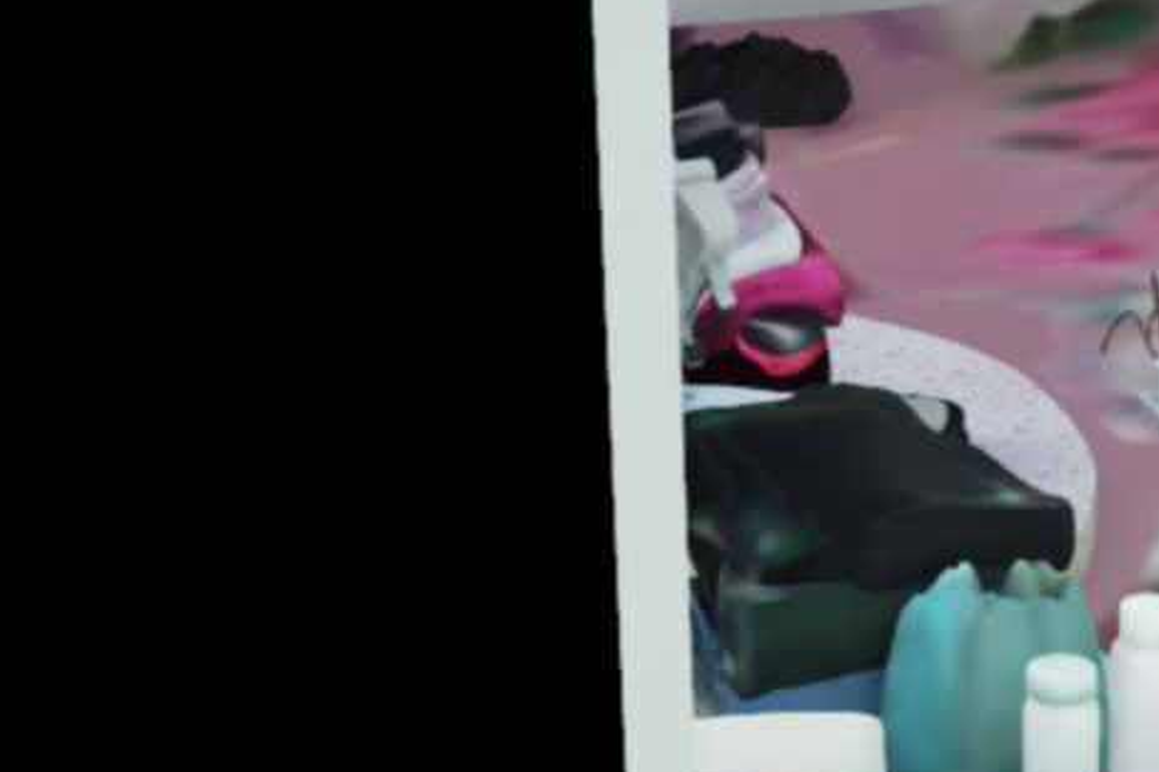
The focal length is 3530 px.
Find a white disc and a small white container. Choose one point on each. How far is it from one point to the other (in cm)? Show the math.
White disc: at (843, 740), depth ~ 273.6 cm
Small white container: at (1072, 733), depth ~ 275.1 cm
Gap in the image plane ~ 18.0 cm
Depth gap = 275.1 - 273.6 = 1.5 cm
Straight-line distance = sqrt(gap in the image plane**2 + depth gap**2) = sqrt(18.0**2 + 1.5**2) = 18.1 cm
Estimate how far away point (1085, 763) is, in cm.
276.4
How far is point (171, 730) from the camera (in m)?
2.282
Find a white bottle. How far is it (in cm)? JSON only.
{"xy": [1145, 678], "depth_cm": 274.8}
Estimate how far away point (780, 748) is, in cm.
269.8
